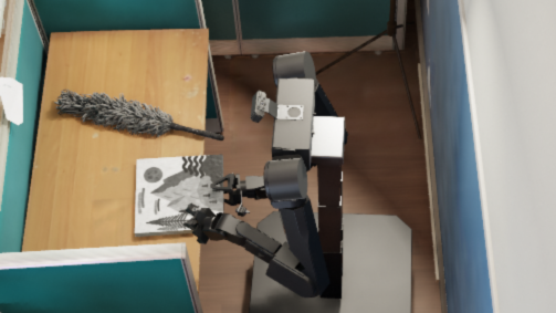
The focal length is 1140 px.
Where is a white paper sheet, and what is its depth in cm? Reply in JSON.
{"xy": [10, 106], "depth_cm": 376.7}
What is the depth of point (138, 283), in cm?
338.9
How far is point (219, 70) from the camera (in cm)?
517.6
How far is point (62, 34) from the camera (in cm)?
432.4
